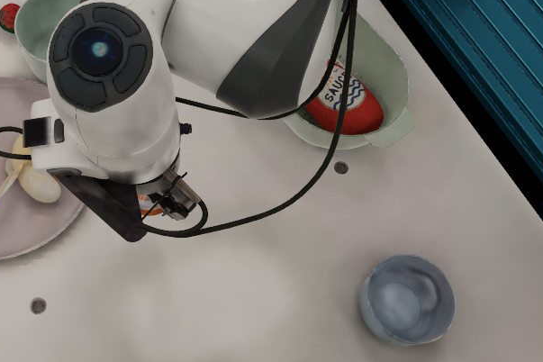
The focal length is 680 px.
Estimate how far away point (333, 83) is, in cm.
90.9
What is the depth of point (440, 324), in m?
0.837
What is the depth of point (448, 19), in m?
1.062
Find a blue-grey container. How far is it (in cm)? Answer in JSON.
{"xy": [429, 302], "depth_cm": 87.7}
